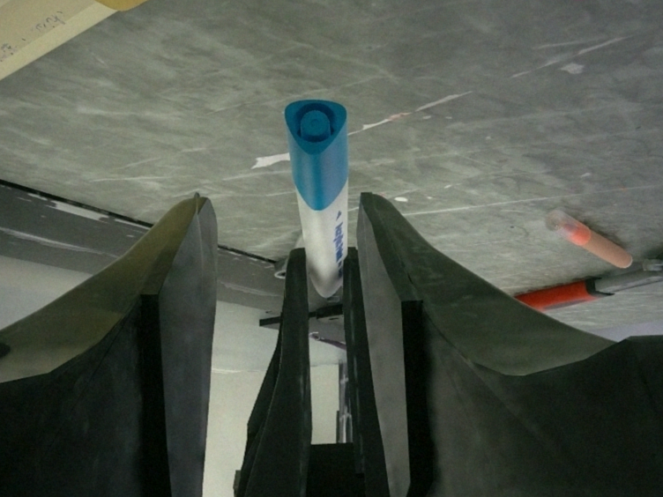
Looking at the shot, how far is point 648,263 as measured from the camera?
496 mm

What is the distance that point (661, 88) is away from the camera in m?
0.275

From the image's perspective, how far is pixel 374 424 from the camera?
0.677 ft

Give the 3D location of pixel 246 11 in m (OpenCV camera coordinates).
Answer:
(-0.027, -0.074, 0.222)

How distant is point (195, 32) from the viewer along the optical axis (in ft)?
0.761

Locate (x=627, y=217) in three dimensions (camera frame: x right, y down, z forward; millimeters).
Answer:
(178, -19, 426)

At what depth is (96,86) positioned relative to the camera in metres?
0.264

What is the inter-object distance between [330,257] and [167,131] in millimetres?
132

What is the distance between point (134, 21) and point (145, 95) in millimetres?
48

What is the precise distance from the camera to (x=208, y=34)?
0.234 metres

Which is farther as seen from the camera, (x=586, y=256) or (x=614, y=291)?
(x=614, y=291)

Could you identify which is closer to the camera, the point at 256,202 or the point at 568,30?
the point at 568,30

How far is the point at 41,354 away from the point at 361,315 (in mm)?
150

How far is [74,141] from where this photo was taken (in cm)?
30.8

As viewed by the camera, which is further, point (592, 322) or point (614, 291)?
point (592, 322)

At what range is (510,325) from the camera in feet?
0.256

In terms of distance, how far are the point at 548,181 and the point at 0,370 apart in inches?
13.28

